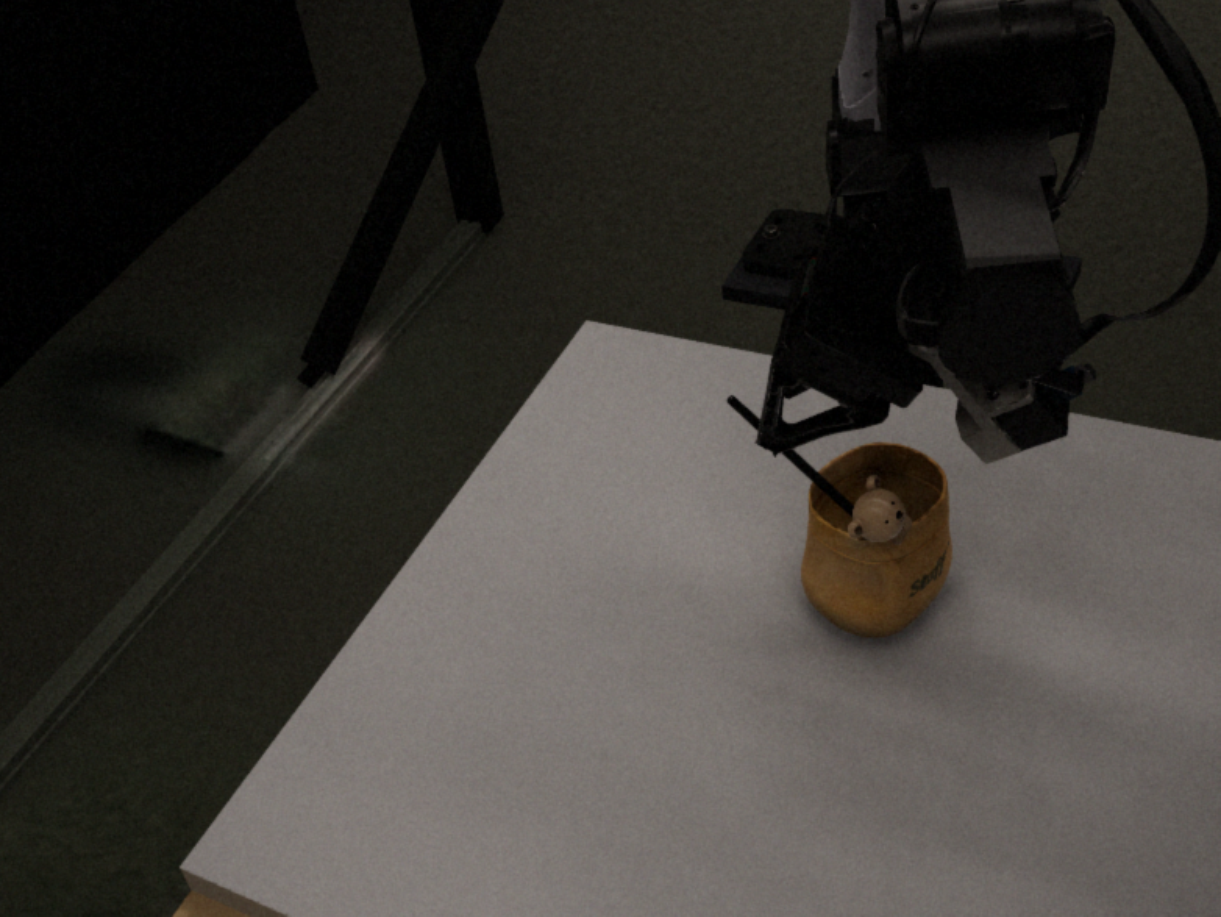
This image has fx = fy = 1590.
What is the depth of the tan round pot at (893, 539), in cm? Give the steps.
Actual size ≈ 10.9 cm
Edges: (868, 637), (889, 443)
Apparent size = √((889 − 868)² + (637 − 443)²) = 195 px
Distance = focal length × actual size / apparent size = 1590 × 10.9 / 195 = 88.9 cm
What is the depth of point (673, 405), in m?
1.076
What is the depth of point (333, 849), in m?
0.856
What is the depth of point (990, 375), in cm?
67.5
